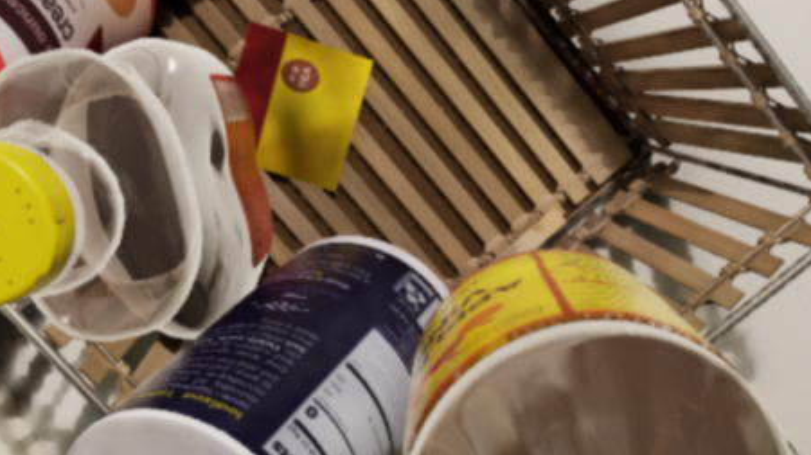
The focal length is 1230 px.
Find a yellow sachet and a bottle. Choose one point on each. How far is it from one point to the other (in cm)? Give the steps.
Yellow sachet: pixel (281, 72), depth ≈ 48.7 cm
Bottle: pixel (527, 427), depth ≈ 18.9 cm
Offset across the image ≈ 16.2 cm
Depth offset = 48.7 - 18.9 = 29.8 cm
Straight-line distance = √(offset across the image² + depth offset²) = √(16.2² + 29.8²) = 33.9 cm
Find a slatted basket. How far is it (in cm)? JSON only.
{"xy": [533, 119], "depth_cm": 49.8}
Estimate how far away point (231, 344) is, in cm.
38.1
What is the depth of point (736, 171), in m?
0.463
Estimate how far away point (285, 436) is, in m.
0.355
